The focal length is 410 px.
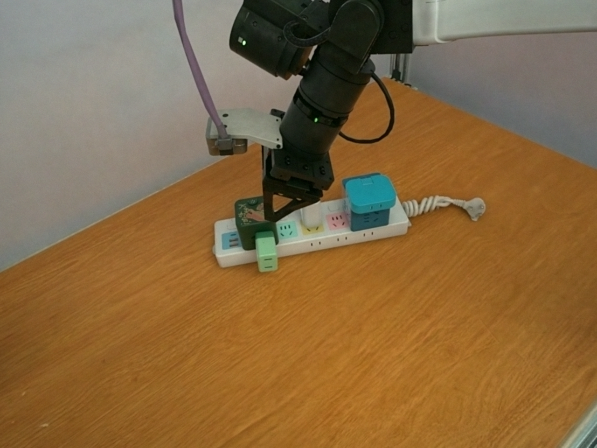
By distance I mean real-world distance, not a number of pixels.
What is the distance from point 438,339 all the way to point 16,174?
666mm

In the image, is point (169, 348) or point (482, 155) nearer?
point (169, 348)

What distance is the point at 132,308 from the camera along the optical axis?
1.981 ft

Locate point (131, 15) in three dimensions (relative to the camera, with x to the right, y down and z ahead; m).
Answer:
(-0.250, -0.312, 0.616)

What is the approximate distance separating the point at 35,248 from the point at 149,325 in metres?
0.305

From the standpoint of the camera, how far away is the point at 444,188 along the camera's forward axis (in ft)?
2.360

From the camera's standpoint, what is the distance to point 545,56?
2.462 ft

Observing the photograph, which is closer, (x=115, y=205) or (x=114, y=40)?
(x=114, y=40)

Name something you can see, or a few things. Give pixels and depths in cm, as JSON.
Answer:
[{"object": "white power strip", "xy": [288, 227], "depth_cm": 65.2}, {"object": "light green plug", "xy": [269, 256], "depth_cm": 56.6}, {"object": "light blue plug", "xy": [380, 198], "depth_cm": 56.6}]

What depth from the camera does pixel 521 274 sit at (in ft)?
1.916

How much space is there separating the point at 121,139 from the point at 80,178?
9.4 cm

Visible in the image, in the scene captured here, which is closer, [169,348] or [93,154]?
[169,348]

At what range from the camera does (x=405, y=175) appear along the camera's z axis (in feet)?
2.468

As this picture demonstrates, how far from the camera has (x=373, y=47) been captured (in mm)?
320

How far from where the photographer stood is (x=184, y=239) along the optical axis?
692 mm

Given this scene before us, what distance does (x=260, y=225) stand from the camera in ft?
1.919

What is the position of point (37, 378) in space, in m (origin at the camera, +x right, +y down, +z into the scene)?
(-0.342, 0.202, 0.541)

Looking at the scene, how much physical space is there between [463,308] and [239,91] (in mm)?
559
